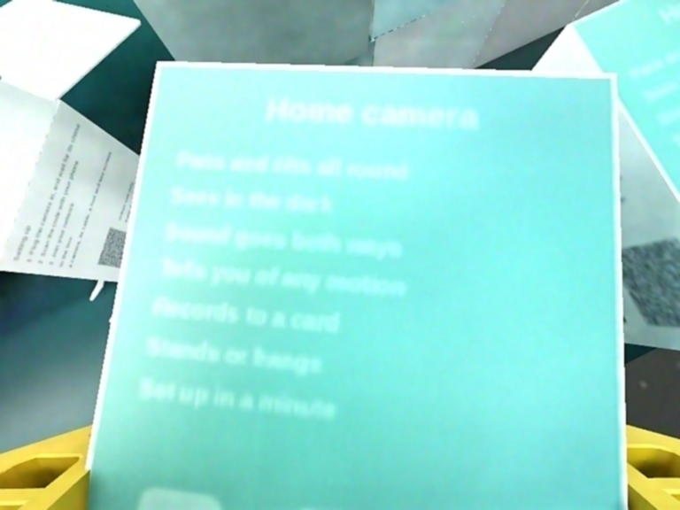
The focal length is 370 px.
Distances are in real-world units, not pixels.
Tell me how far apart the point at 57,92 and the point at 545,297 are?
0.231 metres

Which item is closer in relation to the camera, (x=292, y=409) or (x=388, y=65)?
(x=292, y=409)

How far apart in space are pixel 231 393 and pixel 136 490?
22 mm

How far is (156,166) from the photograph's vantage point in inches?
2.76

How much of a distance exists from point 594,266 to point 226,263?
0.207 ft

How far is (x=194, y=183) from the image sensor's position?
6.9 cm

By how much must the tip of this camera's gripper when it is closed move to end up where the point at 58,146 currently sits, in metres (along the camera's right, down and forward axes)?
(-0.144, -0.096, 0.095)

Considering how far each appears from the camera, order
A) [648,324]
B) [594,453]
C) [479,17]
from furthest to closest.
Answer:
[479,17], [648,324], [594,453]

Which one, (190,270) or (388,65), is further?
(388,65)

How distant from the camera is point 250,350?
0.063 meters

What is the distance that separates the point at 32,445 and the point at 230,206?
0.198ft

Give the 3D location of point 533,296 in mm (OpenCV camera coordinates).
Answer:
(32, 7, 61)

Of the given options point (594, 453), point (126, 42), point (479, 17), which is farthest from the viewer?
point (126, 42)

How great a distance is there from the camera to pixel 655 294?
0.367ft

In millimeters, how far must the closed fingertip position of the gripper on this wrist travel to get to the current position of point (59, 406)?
266

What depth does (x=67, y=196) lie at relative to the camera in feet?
0.652

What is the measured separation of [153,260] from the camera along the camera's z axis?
67 mm

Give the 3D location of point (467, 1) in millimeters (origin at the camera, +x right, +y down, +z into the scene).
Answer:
(70, -139, 200)

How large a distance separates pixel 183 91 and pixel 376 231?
0.047 metres

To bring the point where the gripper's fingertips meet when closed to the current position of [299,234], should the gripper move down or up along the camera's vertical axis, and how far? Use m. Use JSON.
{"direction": "up", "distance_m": 0.044}

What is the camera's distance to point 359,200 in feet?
0.216

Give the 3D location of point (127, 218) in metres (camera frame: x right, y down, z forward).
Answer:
(-0.147, -0.025, 0.253)

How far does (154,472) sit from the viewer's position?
0.202 ft

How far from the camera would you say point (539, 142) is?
65mm

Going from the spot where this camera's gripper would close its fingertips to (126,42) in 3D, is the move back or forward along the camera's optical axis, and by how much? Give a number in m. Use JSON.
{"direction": "forward", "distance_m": 0.202}

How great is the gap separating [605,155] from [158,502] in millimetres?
96

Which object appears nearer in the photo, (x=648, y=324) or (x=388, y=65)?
(x=648, y=324)
